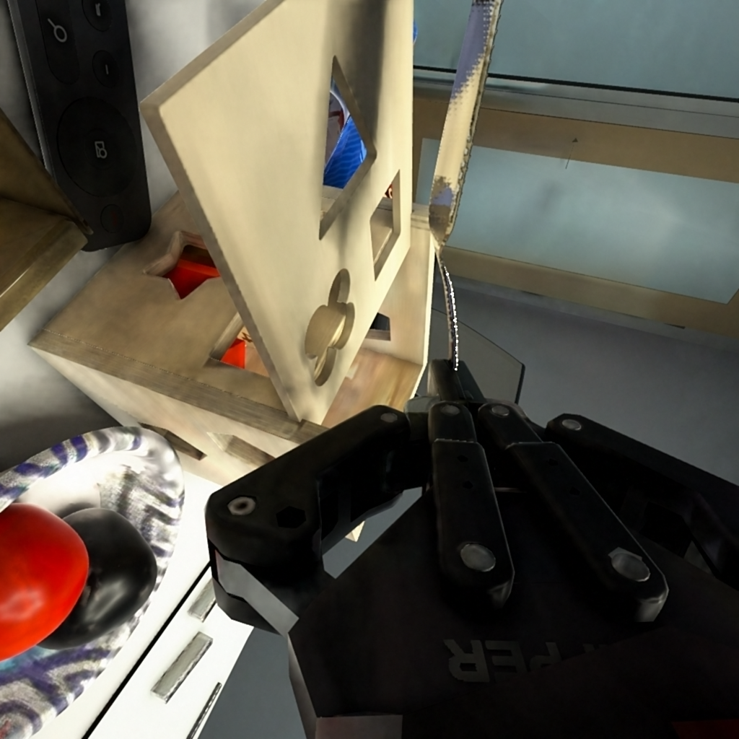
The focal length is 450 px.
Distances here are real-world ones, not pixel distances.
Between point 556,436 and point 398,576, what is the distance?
65 millimetres

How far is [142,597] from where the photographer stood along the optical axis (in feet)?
0.74

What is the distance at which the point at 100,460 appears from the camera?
0.24 meters

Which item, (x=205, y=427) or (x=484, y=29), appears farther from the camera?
(x=205, y=427)

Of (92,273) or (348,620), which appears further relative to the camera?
(92,273)

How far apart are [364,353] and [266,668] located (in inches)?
61.51

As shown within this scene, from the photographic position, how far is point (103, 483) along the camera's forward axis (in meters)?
0.25

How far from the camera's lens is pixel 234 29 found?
0.280ft

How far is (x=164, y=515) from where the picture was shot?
0.869 feet

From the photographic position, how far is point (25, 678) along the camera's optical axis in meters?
0.22

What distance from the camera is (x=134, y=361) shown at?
7.28 inches

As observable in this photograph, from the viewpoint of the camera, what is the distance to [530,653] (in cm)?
6.6

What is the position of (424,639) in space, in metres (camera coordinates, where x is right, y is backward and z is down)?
(0.008, -0.067, 0.040)

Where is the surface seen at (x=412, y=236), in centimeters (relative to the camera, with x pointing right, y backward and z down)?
(2.2, -23.5, -7.0)

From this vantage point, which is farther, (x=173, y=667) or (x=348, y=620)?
(x=173, y=667)

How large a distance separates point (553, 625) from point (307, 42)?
5.01 inches

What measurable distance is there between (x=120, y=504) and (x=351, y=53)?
257 millimetres
